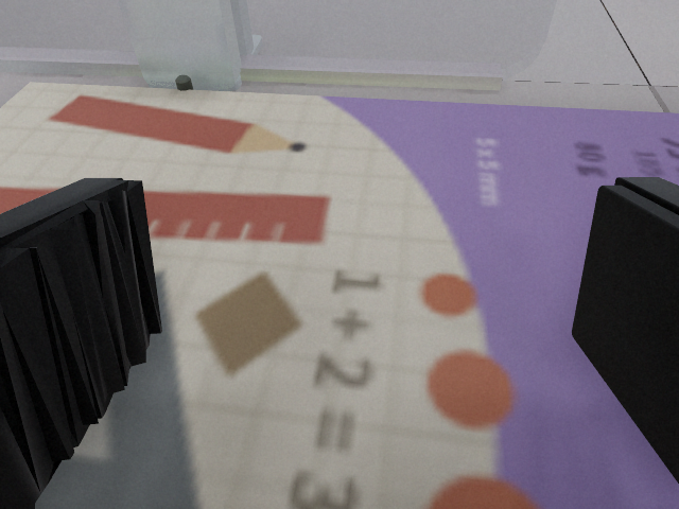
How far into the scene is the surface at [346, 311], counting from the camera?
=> Close to 0.111 m.
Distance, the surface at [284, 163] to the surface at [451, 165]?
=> That's roughly 0.049 m.
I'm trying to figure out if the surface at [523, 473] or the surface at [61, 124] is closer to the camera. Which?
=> The closer one is the surface at [523, 473].
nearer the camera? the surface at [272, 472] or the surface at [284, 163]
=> the surface at [272, 472]
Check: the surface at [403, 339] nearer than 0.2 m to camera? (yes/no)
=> yes
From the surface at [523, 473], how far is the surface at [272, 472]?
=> 0.043 m or so.
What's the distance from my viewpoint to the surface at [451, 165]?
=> Close to 0.145 m.
